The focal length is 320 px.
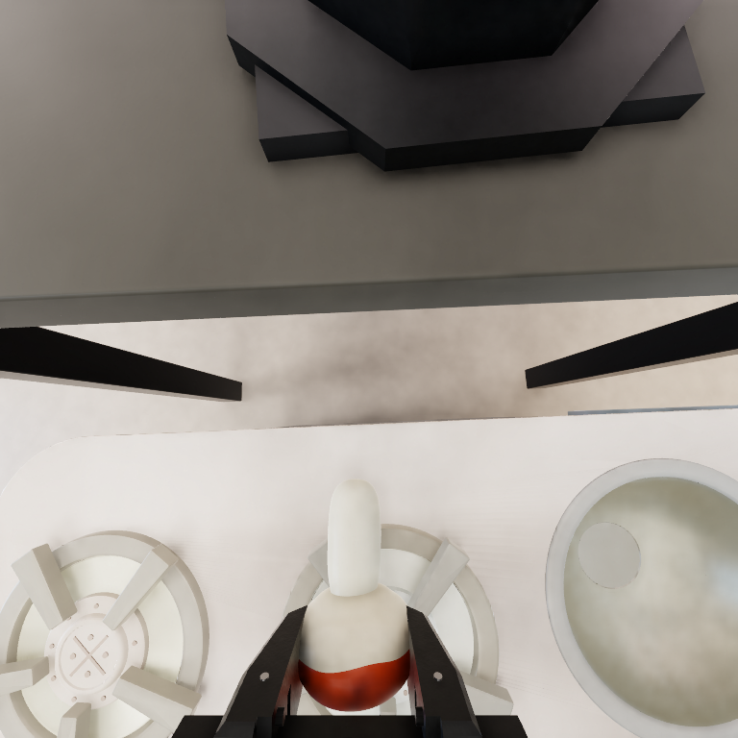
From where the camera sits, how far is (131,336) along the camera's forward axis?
0.848 metres

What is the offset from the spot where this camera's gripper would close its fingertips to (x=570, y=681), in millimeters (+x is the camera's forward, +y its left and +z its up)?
(53, -124, -72)

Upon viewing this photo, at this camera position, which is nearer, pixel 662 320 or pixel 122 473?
pixel 122 473

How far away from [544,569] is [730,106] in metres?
0.231

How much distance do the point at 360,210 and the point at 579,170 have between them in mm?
73

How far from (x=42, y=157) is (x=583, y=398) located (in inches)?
38.11

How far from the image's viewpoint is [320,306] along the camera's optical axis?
0.385 ft

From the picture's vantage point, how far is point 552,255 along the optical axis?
9.9cm

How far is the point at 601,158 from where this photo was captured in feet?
0.342

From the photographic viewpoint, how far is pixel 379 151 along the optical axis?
96mm

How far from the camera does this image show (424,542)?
0.637ft

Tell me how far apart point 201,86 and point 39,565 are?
0.263 metres

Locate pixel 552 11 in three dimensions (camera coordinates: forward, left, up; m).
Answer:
(0.084, -0.049, 0.095)

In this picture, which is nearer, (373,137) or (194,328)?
(373,137)

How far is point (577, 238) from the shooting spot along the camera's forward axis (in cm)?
10.0

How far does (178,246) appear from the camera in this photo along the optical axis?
102 mm

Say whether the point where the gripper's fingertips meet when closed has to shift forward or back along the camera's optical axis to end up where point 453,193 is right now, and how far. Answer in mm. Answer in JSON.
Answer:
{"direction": "back", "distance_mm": 31}

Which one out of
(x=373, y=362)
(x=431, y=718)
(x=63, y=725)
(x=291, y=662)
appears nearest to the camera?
(x=431, y=718)

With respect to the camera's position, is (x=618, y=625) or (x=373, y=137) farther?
(x=618, y=625)

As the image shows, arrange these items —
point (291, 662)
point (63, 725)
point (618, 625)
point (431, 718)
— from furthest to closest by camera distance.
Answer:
point (618, 625), point (63, 725), point (291, 662), point (431, 718)

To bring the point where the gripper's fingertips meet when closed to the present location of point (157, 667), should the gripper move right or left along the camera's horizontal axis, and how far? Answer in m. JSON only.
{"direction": "left", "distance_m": 0.121}

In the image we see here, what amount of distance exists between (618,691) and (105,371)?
56.4cm

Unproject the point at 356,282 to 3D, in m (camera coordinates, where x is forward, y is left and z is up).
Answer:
(0.100, 0.004, 0.027)

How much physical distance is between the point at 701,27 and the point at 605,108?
6.7cm

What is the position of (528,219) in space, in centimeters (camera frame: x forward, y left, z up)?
(10.1, -5.1, 4.8)

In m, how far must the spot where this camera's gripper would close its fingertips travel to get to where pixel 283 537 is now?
0.084

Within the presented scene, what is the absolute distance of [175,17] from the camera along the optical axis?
11.6 cm
